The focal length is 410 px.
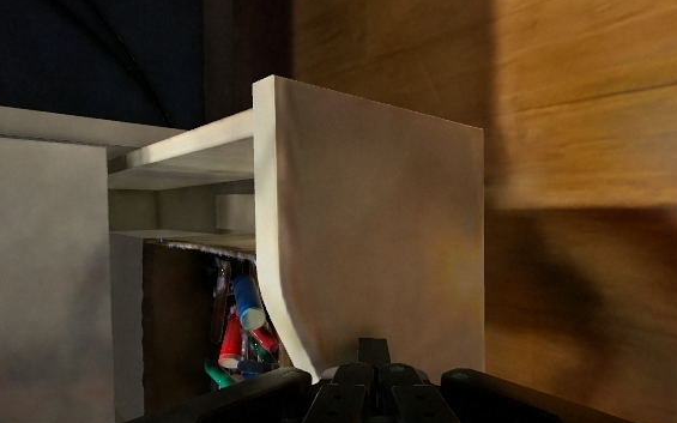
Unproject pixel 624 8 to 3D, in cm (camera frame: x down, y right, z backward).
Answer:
(-23.4, 33.3, -46.3)

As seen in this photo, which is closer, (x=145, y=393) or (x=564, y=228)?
(x=145, y=393)

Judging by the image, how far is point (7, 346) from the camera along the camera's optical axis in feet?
0.873

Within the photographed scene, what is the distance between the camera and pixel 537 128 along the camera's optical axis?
1.766ft

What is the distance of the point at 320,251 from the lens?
0.523 ft

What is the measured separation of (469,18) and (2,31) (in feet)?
2.920

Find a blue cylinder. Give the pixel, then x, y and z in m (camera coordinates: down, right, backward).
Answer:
[255, 318], at (0.070, -0.053, -0.267)

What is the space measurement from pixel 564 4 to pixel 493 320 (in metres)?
0.434

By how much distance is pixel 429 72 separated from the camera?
672mm

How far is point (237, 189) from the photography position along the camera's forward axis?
44.3 cm

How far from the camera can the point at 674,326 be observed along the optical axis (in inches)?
16.66

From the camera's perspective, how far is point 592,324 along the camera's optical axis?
0.484 meters

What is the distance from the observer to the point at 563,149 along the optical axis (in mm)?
512

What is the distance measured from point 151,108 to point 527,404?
1105 millimetres

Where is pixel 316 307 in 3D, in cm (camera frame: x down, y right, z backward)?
(3.7, -0.8, -15.8)

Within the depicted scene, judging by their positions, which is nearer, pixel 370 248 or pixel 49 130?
pixel 370 248

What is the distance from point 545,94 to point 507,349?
356 millimetres

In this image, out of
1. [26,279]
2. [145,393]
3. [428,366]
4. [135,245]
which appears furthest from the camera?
[135,245]
